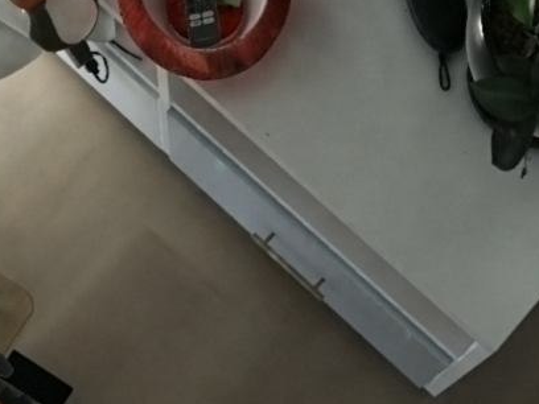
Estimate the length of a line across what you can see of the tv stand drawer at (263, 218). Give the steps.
Real size ≈ 51.0 cm
Edges: (167, 132), (437, 375)
Size in pixels = sqrt((437 - 167)^2 + (375 - 132)^2) = 363 px
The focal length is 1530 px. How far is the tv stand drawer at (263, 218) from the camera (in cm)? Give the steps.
Depth = focal length * real size / size in pixels = 1530 * 51.0 / 363 = 215.0 cm
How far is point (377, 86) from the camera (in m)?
1.90
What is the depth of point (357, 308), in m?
2.15
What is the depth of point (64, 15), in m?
1.81
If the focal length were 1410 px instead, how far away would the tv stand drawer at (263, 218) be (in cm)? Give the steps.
Depth = focal length * real size / size in pixels = 1410 * 51.0 / 363 = 198.1 cm
